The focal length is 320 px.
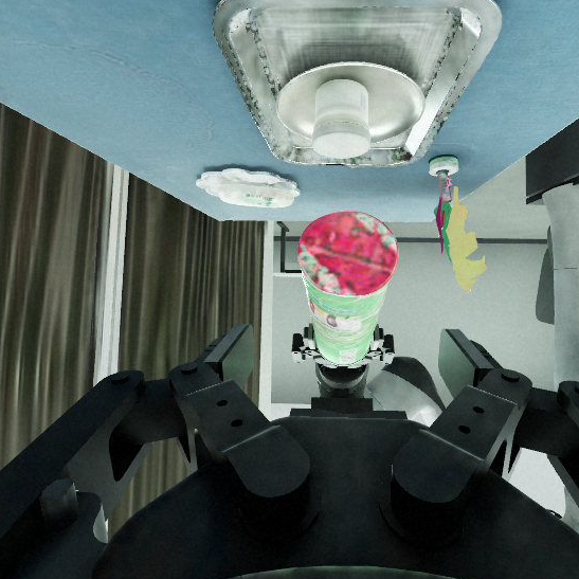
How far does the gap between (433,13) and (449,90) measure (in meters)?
0.068

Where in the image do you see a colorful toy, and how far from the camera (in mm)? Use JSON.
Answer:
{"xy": [454, 223], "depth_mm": 393}

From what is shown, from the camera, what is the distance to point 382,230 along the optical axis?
219mm

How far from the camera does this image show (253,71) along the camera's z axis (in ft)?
0.820

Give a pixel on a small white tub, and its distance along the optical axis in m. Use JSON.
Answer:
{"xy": [333, 97], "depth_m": 0.255}

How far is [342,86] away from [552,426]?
27.3 cm

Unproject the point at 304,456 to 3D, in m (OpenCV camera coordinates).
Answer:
(0.004, 0.030, 0.060)

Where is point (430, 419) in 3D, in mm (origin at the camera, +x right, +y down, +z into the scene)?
(260, 231, 550)

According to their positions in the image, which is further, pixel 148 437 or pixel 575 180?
pixel 575 180

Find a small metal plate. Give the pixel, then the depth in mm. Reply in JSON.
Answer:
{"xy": [387, 107], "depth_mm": 291}

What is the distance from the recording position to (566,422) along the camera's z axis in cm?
8.1

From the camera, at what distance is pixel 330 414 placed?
0.280ft

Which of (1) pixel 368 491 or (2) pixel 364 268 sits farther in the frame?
(2) pixel 364 268

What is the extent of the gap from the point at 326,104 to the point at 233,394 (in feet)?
0.848

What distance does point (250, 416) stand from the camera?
0.076 meters

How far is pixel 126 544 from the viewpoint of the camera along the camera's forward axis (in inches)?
2.29

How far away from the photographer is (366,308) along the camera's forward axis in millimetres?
228

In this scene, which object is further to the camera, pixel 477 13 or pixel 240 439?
pixel 477 13

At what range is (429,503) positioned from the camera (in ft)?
0.160

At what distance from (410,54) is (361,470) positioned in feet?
0.917

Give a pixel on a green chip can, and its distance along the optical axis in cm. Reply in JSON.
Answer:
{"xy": [362, 271], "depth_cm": 20.8}
